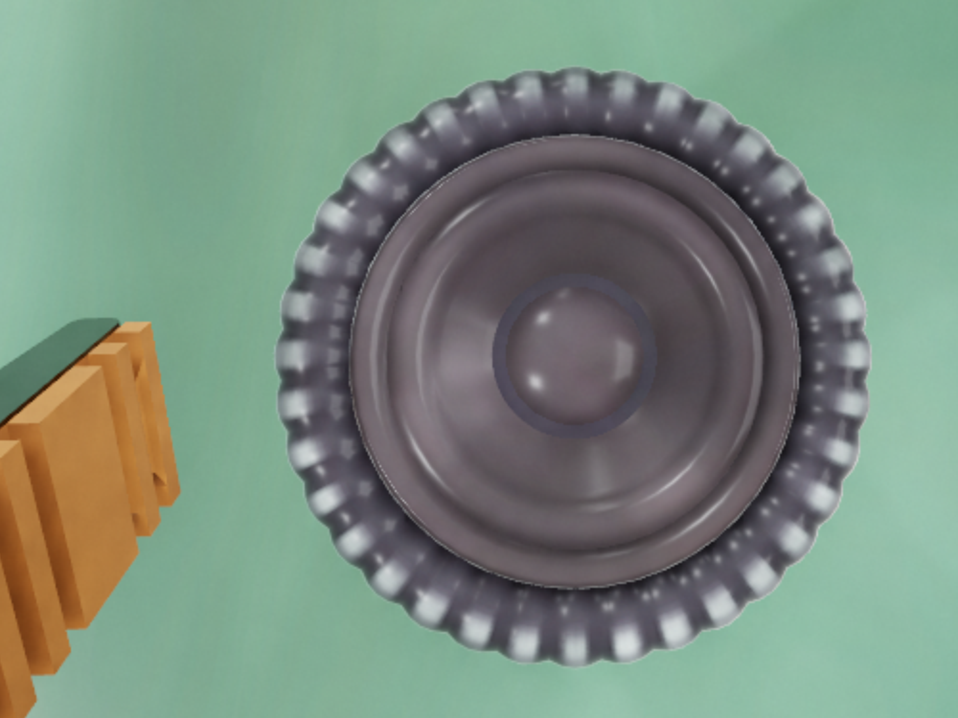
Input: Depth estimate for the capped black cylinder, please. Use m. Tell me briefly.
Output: Depth: 0.088 meters.
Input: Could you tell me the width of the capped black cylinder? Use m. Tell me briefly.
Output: Close to 0.058 meters.
